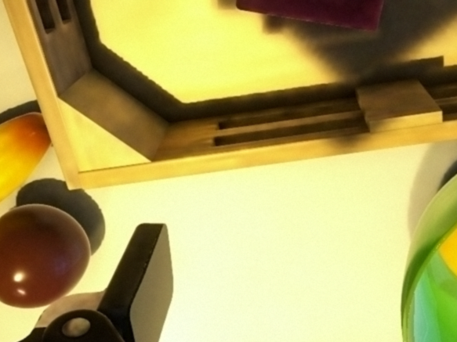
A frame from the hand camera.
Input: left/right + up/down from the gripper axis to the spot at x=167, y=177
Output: left 2.4 in and down 0.9 in
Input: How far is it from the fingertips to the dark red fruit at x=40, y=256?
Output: around 6.9 in
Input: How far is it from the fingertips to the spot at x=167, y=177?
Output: around 4.3 in
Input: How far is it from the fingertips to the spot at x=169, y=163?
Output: around 4.3 in
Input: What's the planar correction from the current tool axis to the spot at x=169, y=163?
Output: left 2.3 in and down 0.7 in
